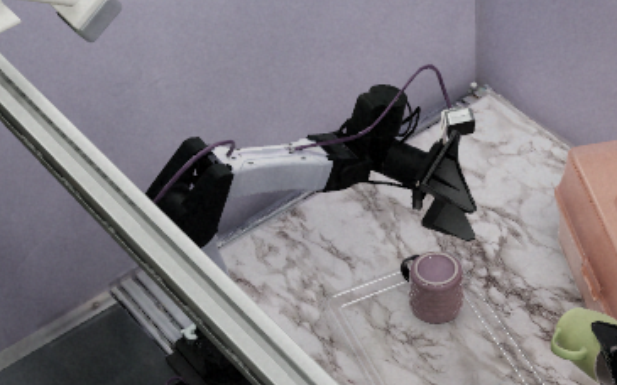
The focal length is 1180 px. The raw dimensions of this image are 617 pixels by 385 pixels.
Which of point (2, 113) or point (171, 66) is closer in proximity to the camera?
point (2, 113)

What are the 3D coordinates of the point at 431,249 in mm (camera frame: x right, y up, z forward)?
(212, -97, 2032)

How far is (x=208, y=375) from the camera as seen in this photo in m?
1.83

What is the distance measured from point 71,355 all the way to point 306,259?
1.389 ft

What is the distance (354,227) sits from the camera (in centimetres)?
208.2

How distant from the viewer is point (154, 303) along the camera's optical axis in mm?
2008

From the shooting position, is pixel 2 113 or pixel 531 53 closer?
pixel 2 113

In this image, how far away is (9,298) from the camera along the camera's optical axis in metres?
1.89

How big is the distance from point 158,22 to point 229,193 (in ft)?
1.19

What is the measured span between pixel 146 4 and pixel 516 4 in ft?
2.40

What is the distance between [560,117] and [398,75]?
311 mm

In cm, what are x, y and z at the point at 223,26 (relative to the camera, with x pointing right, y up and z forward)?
(-13.4, 26.4, 187.9)

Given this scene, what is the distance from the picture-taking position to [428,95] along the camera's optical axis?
2.31m

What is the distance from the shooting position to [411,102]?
7.488 feet

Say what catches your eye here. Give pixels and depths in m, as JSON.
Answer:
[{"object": "mauve mug", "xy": [445, 291], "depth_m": 1.860}, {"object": "light green mug", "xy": [582, 336], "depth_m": 1.517}]

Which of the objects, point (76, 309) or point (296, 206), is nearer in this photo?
point (76, 309)

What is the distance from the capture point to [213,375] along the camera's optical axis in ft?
5.95

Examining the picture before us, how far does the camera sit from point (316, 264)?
6.650 ft
